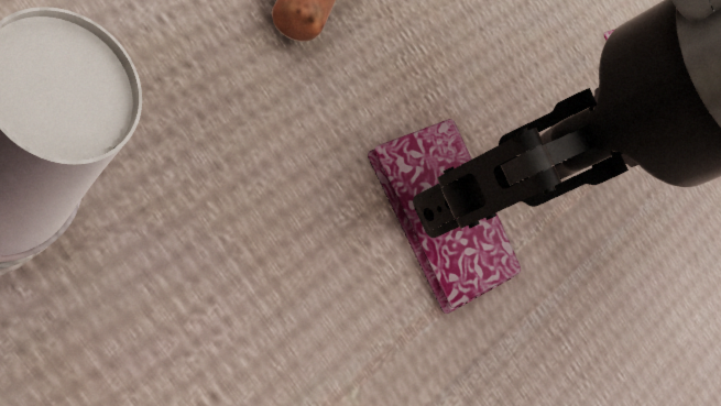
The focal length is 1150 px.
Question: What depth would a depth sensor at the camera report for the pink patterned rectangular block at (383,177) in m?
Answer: 0.558

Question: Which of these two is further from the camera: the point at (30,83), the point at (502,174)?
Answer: point at (502,174)

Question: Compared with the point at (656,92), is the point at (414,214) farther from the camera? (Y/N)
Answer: Y

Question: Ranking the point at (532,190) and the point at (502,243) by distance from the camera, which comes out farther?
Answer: point at (502,243)

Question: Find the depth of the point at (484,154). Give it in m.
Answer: 0.465

